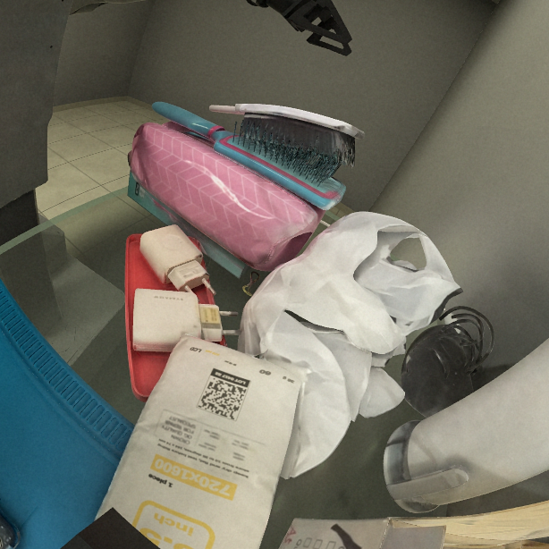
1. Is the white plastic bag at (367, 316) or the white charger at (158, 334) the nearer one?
the white charger
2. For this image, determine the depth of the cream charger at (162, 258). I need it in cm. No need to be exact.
22 cm
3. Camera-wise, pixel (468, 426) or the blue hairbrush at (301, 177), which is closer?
pixel (468, 426)
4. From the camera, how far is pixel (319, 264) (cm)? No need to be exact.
23 cm
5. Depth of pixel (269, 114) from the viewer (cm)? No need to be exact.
22 cm
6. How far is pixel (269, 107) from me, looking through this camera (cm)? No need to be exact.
21 cm
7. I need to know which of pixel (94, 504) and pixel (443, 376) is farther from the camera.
pixel (443, 376)
